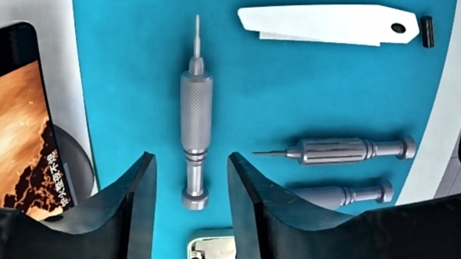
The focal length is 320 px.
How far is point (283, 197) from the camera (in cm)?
8.6
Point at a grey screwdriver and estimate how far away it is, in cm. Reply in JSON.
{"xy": [191, 114], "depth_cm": 16.0}
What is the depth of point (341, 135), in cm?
18.9
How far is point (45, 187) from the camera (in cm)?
14.5
